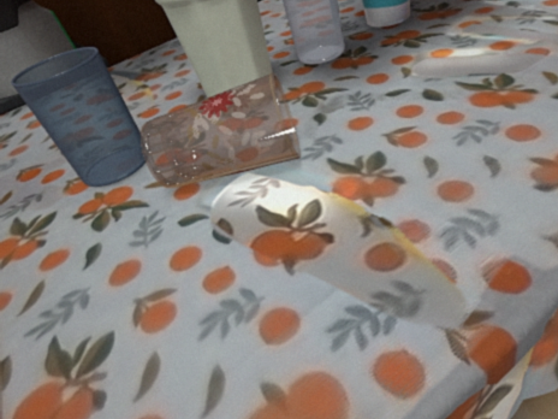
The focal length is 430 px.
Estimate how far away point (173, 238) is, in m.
0.289
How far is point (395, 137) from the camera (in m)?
0.322
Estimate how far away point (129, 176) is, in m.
0.372
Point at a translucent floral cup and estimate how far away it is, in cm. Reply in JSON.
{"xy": [242, 141], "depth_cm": 29.6}
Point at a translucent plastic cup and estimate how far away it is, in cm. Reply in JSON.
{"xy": [308, 31], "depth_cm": 44.7}
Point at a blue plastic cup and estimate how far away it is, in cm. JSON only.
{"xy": [99, 142], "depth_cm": 34.3}
